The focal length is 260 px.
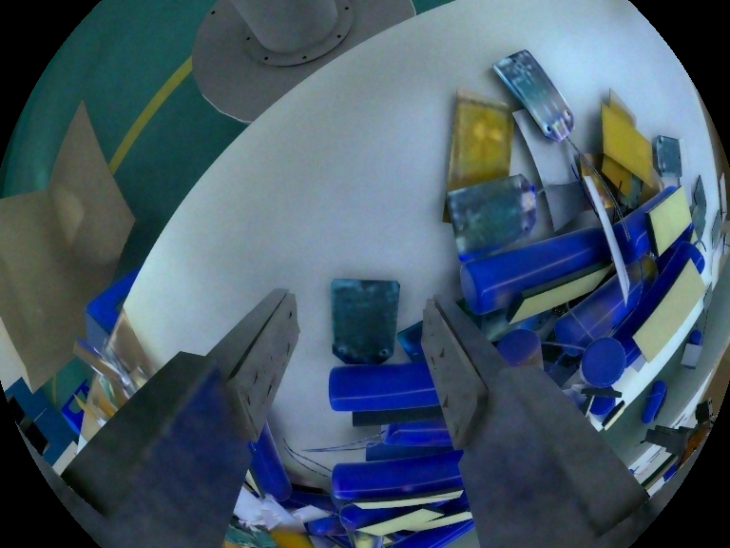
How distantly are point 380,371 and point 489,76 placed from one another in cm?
11.7

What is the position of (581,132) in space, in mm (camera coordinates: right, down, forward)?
(92, -60, 73)

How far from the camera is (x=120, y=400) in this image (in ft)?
0.351

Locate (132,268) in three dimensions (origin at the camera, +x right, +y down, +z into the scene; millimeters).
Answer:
(-1139, -26, 927)

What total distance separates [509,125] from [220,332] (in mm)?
143

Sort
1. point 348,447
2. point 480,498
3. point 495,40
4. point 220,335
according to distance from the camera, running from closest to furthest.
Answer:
point 480,498 < point 495,40 < point 220,335 < point 348,447

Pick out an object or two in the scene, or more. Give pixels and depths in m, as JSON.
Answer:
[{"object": "dark teal board", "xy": [370, 314], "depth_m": 0.095}, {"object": "battery", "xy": [545, 274], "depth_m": 0.073}]

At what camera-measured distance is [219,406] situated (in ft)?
0.101

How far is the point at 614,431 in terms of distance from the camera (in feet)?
0.513

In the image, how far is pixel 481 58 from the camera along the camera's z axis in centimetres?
6.7

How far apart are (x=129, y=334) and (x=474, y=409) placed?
172 mm

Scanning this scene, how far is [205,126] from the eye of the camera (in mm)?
747

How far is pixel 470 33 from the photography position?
6.3 cm

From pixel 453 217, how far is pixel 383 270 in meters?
0.031

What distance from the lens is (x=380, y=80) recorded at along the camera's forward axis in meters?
0.072

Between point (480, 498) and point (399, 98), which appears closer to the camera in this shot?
point (480, 498)

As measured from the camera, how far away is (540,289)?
0.222 ft

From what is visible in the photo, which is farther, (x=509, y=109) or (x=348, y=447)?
(x=348, y=447)
